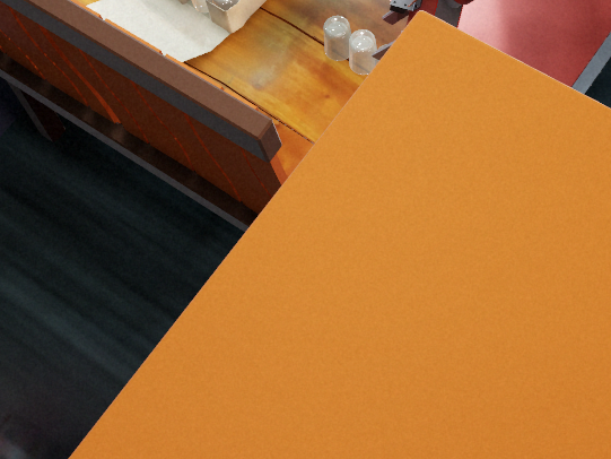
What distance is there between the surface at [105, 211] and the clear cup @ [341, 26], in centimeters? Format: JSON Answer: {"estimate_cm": 72.1}
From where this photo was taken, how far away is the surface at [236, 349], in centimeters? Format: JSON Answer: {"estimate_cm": 92.6}
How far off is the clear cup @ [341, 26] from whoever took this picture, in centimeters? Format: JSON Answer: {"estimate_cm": 179.6}
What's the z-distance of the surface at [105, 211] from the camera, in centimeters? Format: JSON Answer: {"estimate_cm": 226.8}
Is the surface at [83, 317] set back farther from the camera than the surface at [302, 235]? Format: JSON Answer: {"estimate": true}
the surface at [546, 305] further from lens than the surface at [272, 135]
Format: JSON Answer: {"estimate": false}
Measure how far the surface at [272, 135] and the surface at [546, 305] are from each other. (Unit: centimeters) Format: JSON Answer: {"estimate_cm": 47.7}
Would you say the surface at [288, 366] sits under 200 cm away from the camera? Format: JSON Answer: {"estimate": true}
